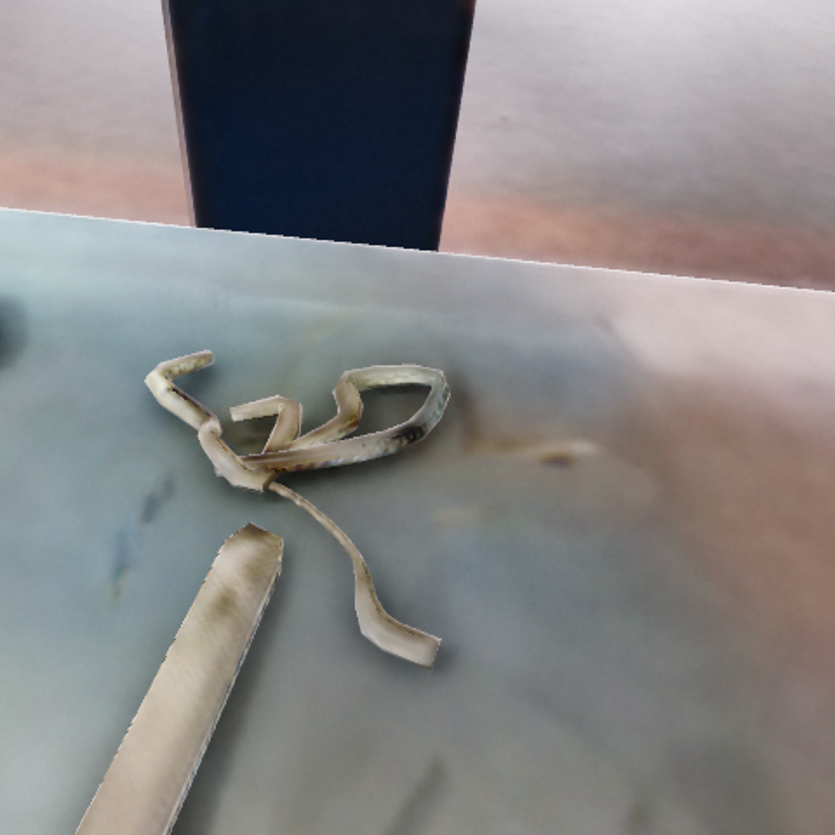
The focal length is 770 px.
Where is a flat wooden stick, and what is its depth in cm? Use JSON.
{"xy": [119, 806], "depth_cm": 11.7}
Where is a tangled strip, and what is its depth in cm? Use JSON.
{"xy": [294, 451], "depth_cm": 16.4}
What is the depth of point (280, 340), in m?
0.203
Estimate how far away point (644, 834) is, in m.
0.125
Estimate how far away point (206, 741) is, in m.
0.126
